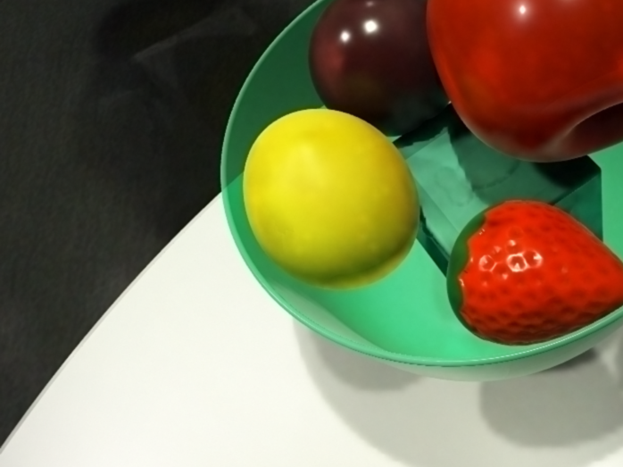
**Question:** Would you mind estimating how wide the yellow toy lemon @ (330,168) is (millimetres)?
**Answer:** 52 mm.

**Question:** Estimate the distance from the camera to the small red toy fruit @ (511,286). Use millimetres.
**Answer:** 188 mm.

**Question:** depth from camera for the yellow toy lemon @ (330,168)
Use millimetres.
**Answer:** 208 mm.

